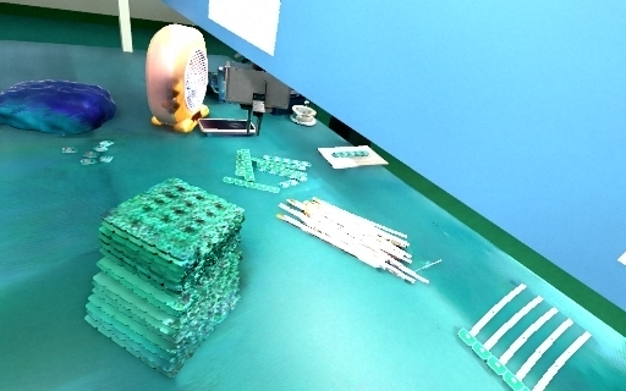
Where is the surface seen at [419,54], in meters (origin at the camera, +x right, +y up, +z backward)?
(0.107, 0.141, -0.328)

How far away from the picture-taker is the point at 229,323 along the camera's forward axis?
1.680 feet

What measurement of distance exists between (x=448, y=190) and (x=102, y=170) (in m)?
0.766

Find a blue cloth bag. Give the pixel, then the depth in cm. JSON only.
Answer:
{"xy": [95, 103], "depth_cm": 91.8}

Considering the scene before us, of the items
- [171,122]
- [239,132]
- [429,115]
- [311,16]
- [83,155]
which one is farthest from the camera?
[239,132]

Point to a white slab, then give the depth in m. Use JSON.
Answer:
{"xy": [325, 152], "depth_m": 1.086}

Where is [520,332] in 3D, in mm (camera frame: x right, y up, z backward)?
(391, -259, -619)

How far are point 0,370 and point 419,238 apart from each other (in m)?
0.764

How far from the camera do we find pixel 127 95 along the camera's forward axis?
1145mm

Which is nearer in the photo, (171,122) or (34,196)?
(34,196)

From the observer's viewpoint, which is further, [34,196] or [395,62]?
[34,196]

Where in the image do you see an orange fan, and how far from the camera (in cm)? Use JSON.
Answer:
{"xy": [166, 75], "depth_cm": 86.2}

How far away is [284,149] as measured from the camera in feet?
3.448

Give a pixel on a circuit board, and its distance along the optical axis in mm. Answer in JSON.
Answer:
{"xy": [511, 379], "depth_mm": 528}

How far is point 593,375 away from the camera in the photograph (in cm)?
57.3

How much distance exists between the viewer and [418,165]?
35.3 centimetres

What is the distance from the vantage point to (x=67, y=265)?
1.762 feet

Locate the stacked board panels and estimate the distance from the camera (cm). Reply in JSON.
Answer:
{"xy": [163, 225], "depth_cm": 51.4}

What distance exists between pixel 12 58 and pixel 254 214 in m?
1.213

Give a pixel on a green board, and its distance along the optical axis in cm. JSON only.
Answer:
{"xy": [250, 169], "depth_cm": 88.9}

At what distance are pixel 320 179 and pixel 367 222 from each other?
8.20 inches

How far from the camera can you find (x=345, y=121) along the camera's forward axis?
433 mm

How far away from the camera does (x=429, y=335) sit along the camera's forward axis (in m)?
0.572
